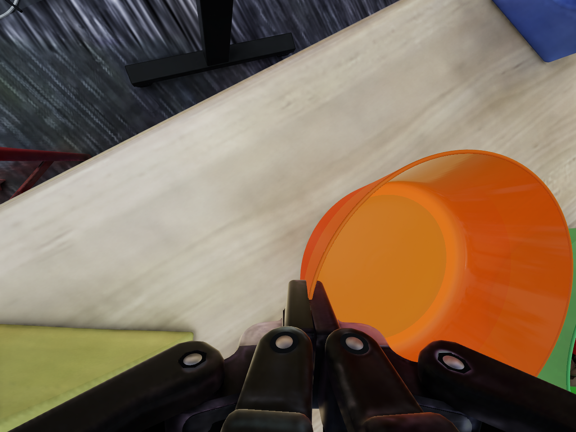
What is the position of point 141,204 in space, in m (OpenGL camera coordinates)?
(-0.064, 0.005, -0.113)

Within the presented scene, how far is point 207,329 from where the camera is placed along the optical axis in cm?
12.7

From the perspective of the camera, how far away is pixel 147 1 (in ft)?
3.043

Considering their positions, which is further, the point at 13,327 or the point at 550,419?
the point at 13,327

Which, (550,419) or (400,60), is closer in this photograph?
(550,419)

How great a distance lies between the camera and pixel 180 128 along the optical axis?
0.113m

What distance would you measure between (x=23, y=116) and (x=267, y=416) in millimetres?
1291

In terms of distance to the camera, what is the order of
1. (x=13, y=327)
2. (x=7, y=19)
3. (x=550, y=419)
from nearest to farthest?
(x=550, y=419)
(x=13, y=327)
(x=7, y=19)

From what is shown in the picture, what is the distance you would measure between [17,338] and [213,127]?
11.2 cm

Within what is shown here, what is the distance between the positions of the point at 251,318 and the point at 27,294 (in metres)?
0.094

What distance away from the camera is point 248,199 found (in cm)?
12.4

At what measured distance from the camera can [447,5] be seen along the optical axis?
136 millimetres

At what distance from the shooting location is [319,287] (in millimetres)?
92

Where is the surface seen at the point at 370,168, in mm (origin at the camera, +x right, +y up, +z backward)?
(43, 25, -138)

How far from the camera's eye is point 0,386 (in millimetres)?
79

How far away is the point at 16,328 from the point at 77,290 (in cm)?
2.4

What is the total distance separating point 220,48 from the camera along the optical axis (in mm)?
828
